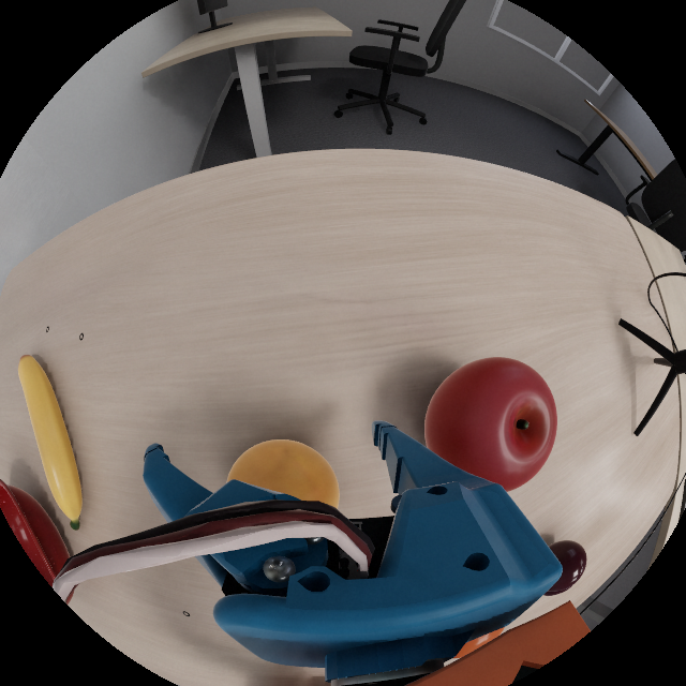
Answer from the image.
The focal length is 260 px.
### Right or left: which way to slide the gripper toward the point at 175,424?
left

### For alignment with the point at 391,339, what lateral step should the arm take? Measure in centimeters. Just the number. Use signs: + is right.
+2.9

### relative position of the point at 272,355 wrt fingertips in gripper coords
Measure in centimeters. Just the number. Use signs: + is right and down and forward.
(-4.9, -2.7, +4.9)

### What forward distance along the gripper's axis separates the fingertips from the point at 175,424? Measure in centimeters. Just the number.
2.6

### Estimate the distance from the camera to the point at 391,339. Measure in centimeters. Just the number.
17.3

